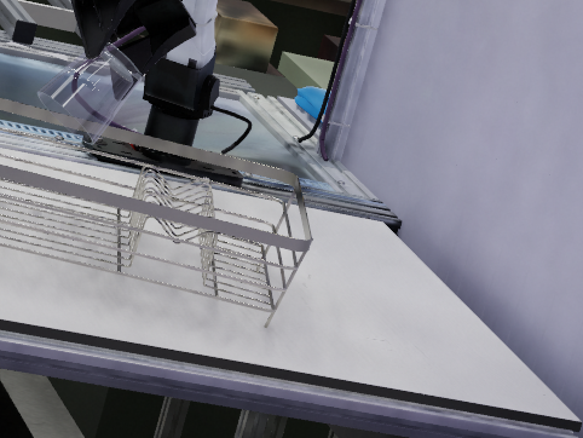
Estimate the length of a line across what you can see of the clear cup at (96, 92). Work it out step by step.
Physical size ≈ 7.4 cm
Edges: (68, 64), (117, 113)
Size in the image = √((117 - 68)² + (113 - 64)²) = 69 px
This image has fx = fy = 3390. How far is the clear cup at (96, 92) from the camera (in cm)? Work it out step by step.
Depth = focal length · physical size / size in the image = 3390 · 7.4 / 69 = 363.6 cm
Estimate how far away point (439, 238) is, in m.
4.184
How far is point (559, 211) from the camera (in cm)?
387.2
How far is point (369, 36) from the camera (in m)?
4.513
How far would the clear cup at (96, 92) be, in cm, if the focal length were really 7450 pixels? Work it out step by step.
Depth = focal length · physical size / size in the image = 7450 · 7.4 / 69 = 799.0 cm
